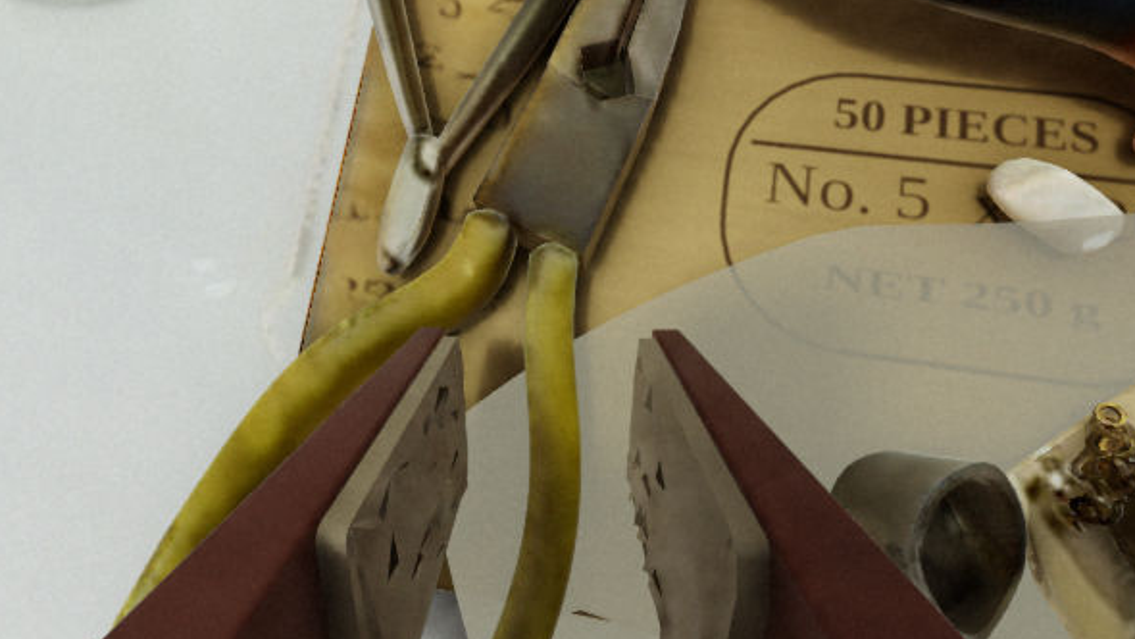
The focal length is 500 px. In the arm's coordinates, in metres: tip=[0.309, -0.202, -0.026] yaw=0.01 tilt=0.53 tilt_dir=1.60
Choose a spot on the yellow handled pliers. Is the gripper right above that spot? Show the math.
Yellow handled pliers: pixel (581, 91)
Where the gripper would land: (548, 410)
Offset right in the picture: about 0.005 m
Offset up in the picture: about 0.053 m
Picture right, in the arm's axes = (cos(yaw), sin(yaw)) = (cos(0.01), sin(0.01)) = (1.000, 0.010)
Picture up, in the arm's axes = (-sin(yaw), cos(yaw)) = (-0.010, 1.000)
Move = offset right * picture right + offset up * picture up = 0.005 * (1.000, 0.010) + 0.053 * (-0.010, 1.000) = (0.004, 0.053) m
Target = tip + move = (0.309, -0.202) + (0.004, 0.053) = (0.313, -0.149) m
Distance to move = sqrt(0.004^2 + 0.053^2) = 0.053 m
Lined up (within 0.02 m)? 0.053 >= 0.02, so no
